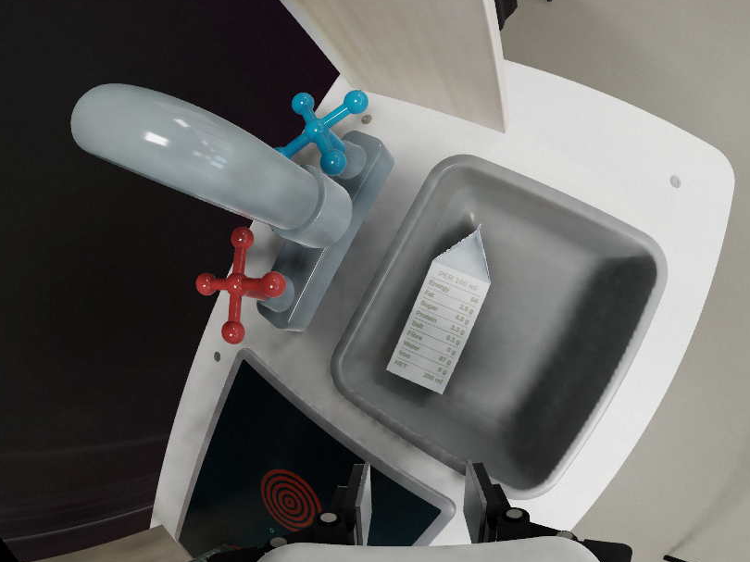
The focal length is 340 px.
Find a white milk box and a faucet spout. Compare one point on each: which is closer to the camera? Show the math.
White milk box: at (461, 289), depth ~ 19.9 cm
Faucet spout: at (193, 146), depth ~ 5.5 cm
Compare the depths: 5.5 < 19.9
Closer to the camera: faucet spout
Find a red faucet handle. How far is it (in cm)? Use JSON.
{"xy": [231, 333], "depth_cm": 14.8}
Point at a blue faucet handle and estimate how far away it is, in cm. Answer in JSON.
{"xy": [332, 157], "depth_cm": 14.7}
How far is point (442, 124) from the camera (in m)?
0.206
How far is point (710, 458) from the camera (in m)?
0.603
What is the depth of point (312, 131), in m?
0.157
